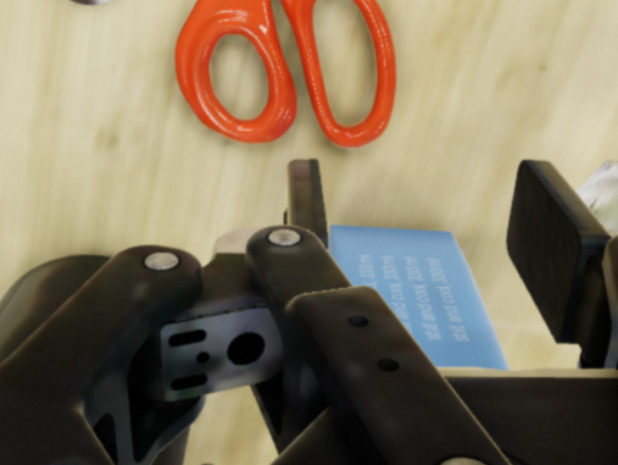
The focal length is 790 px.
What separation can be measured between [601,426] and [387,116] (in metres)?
0.208

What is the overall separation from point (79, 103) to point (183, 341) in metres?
0.201

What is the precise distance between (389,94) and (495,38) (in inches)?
1.71

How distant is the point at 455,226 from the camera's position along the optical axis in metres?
0.316

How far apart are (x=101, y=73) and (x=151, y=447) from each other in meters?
0.205

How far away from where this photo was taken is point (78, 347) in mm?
96

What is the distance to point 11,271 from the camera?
1.058 ft

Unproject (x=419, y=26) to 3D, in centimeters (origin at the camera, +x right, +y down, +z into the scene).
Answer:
(4.0, -7.4, 28.4)

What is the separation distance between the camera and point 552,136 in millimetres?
301

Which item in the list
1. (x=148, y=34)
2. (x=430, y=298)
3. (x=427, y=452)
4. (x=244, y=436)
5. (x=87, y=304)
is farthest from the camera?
(x=244, y=436)

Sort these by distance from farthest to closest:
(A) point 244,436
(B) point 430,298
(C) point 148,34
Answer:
(A) point 244,436, (C) point 148,34, (B) point 430,298

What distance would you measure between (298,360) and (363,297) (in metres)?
0.012

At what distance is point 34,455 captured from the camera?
3.13 inches

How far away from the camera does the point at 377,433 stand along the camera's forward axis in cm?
7.8

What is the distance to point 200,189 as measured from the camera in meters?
0.309

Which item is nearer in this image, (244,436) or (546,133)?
(546,133)

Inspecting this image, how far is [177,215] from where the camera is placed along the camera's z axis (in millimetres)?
313

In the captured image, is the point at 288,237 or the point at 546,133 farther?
the point at 546,133

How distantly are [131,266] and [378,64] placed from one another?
0.186 m

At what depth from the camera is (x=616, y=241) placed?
0.126 meters

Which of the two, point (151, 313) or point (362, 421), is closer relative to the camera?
point (362, 421)

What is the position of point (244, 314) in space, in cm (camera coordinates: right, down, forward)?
(-1.0, 1.2, 11.7)

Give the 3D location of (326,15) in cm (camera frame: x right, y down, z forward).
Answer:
(0.6, -7.7, 28.3)
